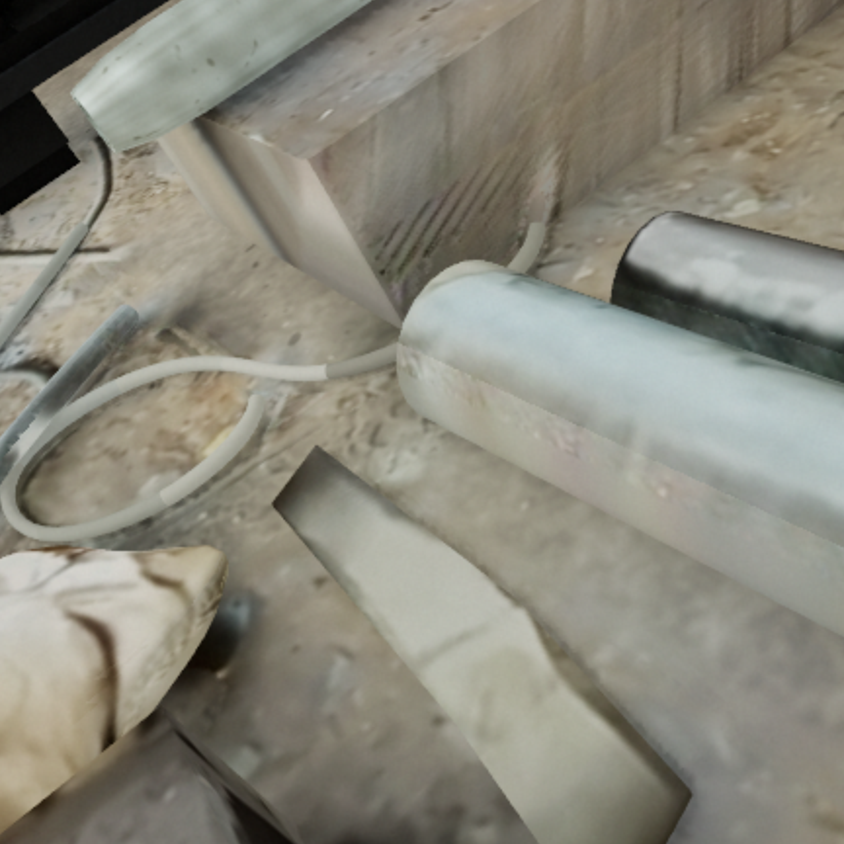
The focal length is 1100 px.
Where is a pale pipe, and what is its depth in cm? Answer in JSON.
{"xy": [817, 477], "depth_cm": 20.4}
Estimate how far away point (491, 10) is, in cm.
33.9
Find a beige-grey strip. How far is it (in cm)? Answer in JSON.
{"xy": [590, 817], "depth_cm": 21.7}
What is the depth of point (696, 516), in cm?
22.2
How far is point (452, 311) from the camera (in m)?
0.279
